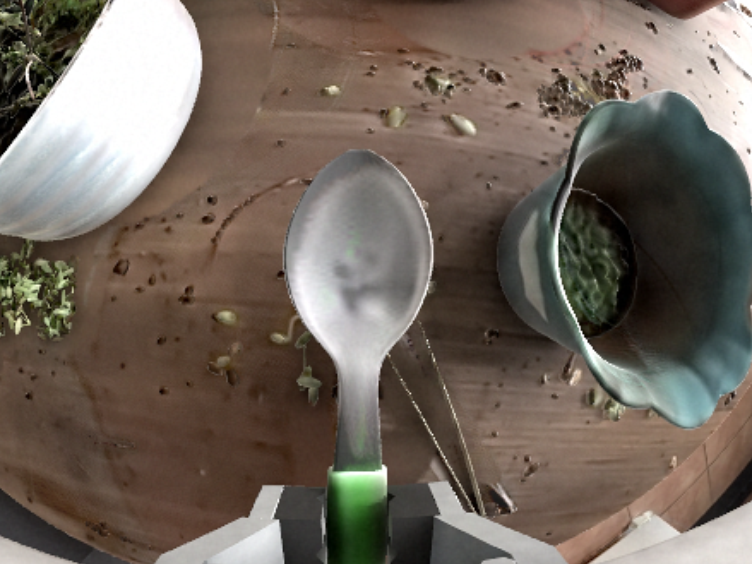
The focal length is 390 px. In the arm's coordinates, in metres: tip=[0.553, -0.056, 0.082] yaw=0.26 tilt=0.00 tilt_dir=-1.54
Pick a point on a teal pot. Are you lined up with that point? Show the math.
Teal pot: pixel (675, 309)
Where the gripper would land: (353, 398)
Error right in the image: about 0.159 m
Error up in the image: about 0.045 m
Image right, in the arm's axes = (cos(yaw), sin(yaw)) = (cos(0.26), sin(0.26)) = (0.966, 0.257)
Image up, in the arm's axes = (-sin(yaw), cos(yaw)) = (-0.257, 0.966)
Move = error right * image right + error up * image up = 0.159 * (0.966, 0.257) + 0.045 * (-0.257, 0.966) = (0.142, 0.084) m
New position = tip + move = (0.553, -0.056) + (0.142, 0.084) = (0.695, 0.028) m
Distance to move = sqrt(0.142^2 + 0.084^2) = 0.165 m
Lined up (within 0.02 m)? 0.165 >= 0.02, so no
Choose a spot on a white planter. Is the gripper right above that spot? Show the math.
White planter: pixel (50, 60)
Where the gripper would land: (353, 398)
Error right in the image: about -0.144 m
Error up in the image: about 0.176 m
Image right, in the arm's axes = (cos(yaw), sin(yaw)) = (cos(0.26), sin(0.26)) = (0.966, 0.257)
Image up, in the arm's axes = (-sin(yaw), cos(yaw)) = (-0.257, 0.966)
Move = error right * image right + error up * image up = -0.144 * (0.966, 0.257) + 0.176 * (-0.257, 0.966) = (-0.184, 0.133) m
New position = tip + move = (0.553, -0.056) + (-0.184, 0.133) = (0.369, 0.077) m
Distance to move = sqrt((-0.184)^2 + 0.133^2) = 0.227 m
Lined up (within 0.02 m)? 0.227 >= 0.02, so no
